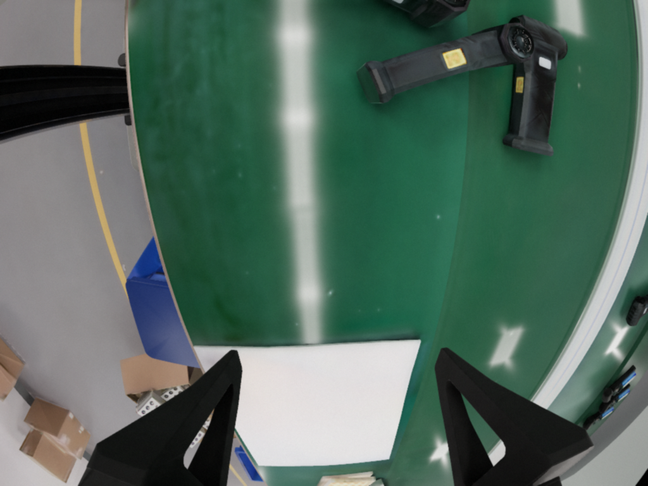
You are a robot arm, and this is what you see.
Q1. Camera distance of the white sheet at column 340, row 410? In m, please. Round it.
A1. 0.46 metres

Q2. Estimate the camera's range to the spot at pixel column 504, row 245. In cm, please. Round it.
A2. 35 centimetres

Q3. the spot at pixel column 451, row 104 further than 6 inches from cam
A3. yes

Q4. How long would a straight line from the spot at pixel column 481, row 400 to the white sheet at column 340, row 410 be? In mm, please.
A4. 444 millimetres

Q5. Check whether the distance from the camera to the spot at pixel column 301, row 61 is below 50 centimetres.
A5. yes

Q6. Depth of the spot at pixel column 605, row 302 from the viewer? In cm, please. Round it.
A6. 40 centimetres

